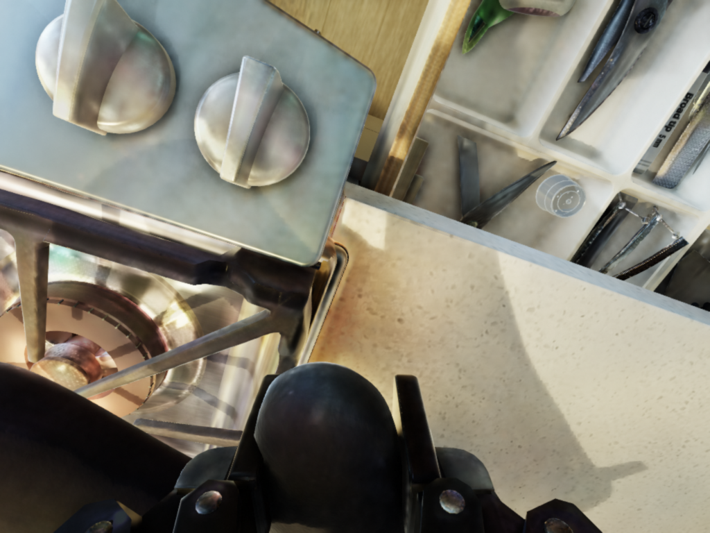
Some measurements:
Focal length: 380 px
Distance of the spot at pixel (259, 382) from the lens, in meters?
0.286 m.

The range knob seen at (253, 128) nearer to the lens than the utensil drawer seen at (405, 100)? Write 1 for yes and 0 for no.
1

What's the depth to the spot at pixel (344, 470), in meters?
0.082 m.

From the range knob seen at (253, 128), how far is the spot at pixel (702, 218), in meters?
0.400 m.

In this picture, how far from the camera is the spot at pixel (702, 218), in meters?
0.340 m.

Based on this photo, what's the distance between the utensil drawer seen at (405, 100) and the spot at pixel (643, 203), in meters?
0.278 m.

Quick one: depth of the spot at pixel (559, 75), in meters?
0.295 m.

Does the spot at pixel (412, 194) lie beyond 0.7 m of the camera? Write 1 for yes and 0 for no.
0

